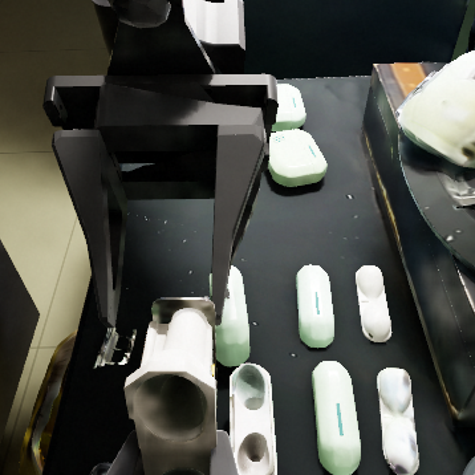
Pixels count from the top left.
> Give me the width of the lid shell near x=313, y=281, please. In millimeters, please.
20 millimeters
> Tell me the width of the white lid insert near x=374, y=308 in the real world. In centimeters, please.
1.7 centimeters
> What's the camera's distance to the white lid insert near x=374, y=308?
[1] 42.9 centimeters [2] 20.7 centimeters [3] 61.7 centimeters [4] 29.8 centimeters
4
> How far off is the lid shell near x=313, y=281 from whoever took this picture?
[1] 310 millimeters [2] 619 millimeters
1
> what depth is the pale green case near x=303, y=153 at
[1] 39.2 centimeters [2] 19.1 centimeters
1
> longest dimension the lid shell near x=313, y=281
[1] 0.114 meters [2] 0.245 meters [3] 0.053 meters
3
